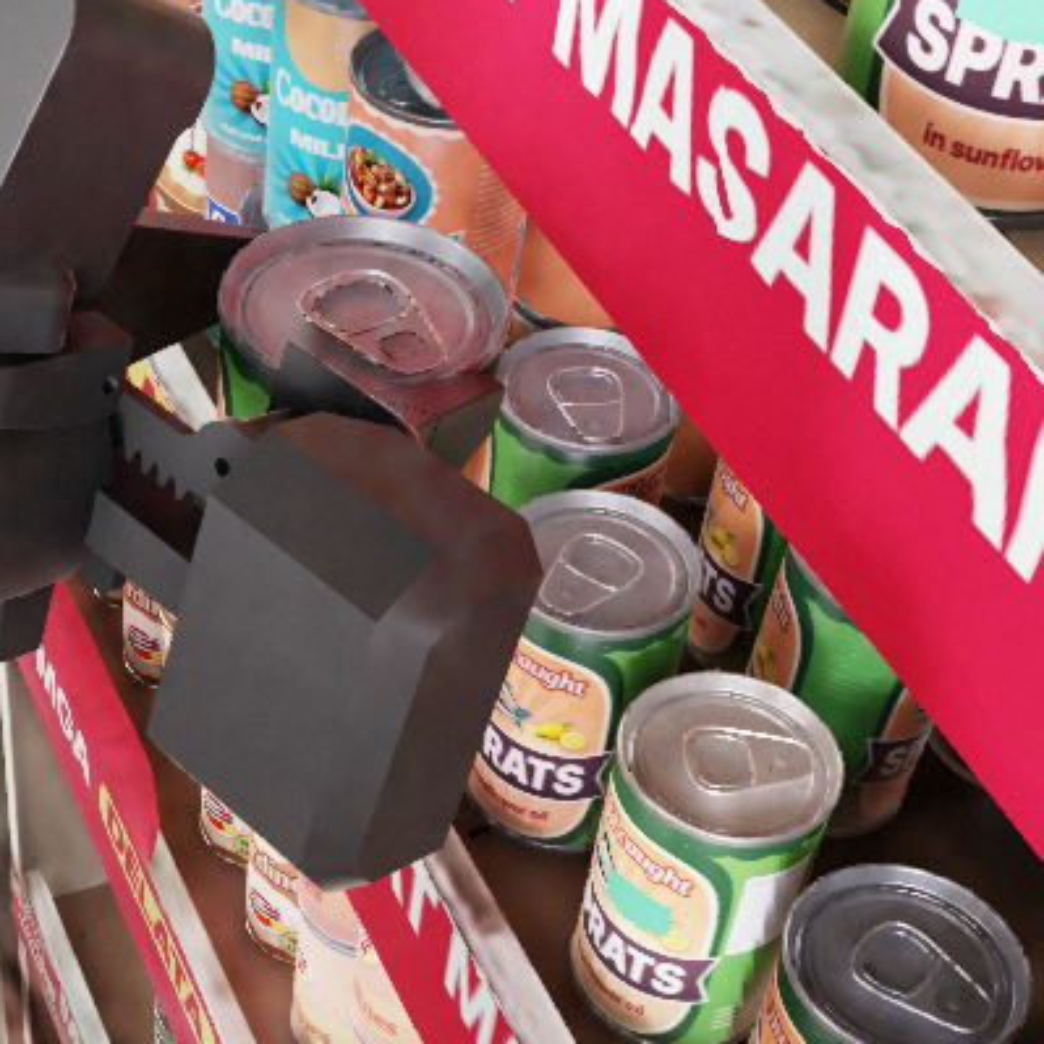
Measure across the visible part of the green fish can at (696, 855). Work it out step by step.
Physical size ≈ 10.1 cm
Opposite edges: (634, 1043), (757, 677)
Size in the image = √((757 - 634)² + (1043 - 677)²) = 386 px
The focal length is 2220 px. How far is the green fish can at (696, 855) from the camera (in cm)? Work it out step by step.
Depth = focal length · physical size / size in the image = 2220 · 10.1 / 386 = 58.1 cm
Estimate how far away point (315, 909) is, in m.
0.826
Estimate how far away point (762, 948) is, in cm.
54.4
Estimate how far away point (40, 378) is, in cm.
31.1
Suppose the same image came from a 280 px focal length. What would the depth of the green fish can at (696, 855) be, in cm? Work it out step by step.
Depth = focal length · physical size / size in the image = 280 · 10.1 / 386 = 7.3 cm
